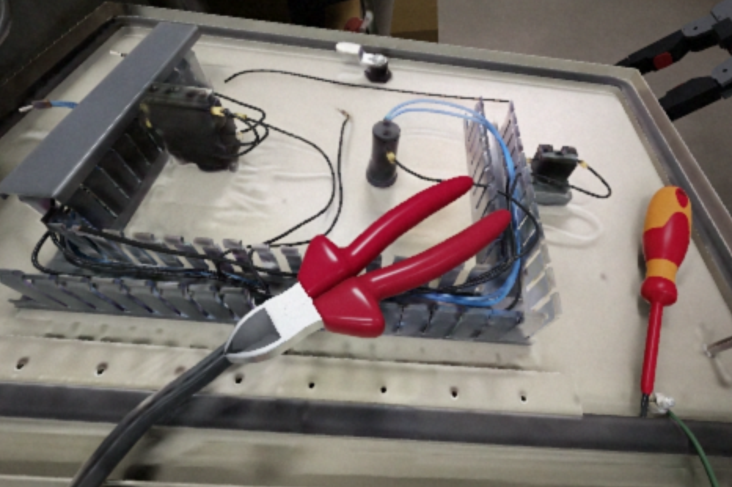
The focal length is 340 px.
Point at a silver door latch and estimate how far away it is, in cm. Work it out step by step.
Position in the image: (358, 51)
Edge pixels: (339, 43), (386, 67)
Apparent span = √((386 − 339)² + (67 − 43)²) = 53 px
Actual span ≈ 5.1 cm
Distance = focal length × actual span ÷ apparent span = 340 × 5.1 ÷ 53 = 32.7 cm
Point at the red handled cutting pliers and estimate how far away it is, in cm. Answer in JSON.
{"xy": [344, 292], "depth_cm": 15.1}
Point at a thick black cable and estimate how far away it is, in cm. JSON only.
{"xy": [126, 435], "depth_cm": 14.6}
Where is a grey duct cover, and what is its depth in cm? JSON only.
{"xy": [30, 178], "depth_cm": 18.4}
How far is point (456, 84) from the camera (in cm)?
36.7
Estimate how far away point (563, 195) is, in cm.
27.1
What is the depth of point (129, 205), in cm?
23.2
